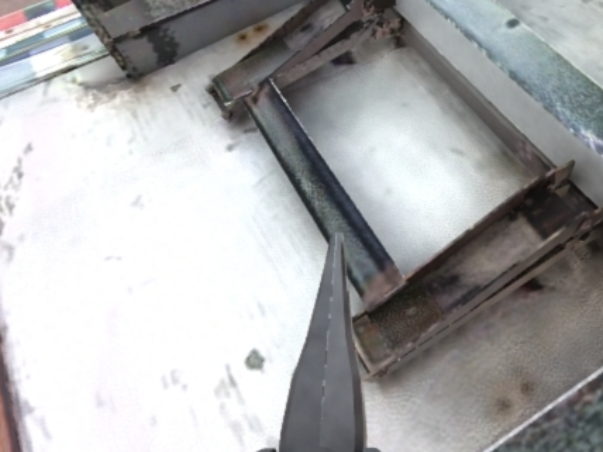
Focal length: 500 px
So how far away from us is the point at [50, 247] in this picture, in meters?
0.309
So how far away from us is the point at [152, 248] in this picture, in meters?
0.294
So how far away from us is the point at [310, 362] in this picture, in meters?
0.108
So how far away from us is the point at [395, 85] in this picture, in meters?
0.314
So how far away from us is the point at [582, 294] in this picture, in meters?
0.222
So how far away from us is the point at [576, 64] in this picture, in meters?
0.289
